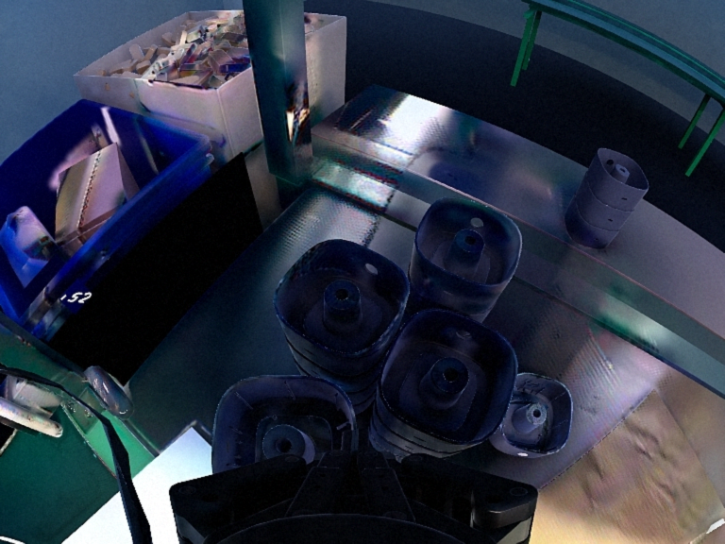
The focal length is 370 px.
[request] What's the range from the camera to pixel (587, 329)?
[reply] 415 mm
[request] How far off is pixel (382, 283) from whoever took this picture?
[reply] 279 mm
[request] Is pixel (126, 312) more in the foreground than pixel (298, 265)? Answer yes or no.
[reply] No
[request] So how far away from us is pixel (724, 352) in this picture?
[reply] 376 mm
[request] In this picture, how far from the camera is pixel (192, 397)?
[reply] 358 mm
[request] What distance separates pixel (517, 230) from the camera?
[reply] 276 mm
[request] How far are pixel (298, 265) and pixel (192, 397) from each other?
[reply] 226 mm
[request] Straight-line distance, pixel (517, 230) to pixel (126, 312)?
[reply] 483 mm
